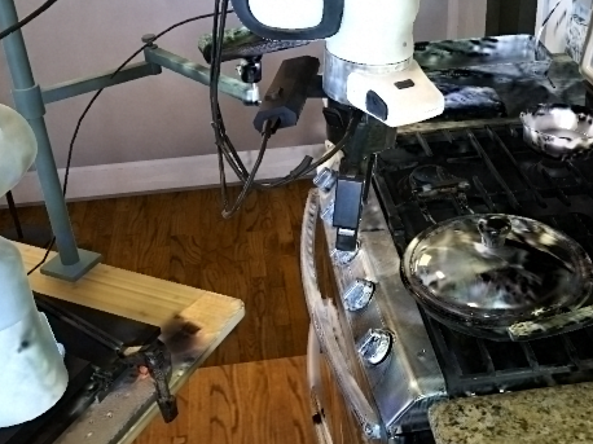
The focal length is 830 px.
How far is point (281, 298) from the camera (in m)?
2.810
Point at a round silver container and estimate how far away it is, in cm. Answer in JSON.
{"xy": [544, 136], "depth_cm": 155.1}
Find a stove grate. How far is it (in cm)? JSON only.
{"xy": [535, 374], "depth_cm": 110.3}
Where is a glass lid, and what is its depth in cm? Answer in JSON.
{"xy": [482, 286], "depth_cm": 111.0}
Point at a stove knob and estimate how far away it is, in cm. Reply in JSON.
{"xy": [374, 343], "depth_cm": 118.0}
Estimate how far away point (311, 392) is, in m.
1.624
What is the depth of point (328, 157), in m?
0.794
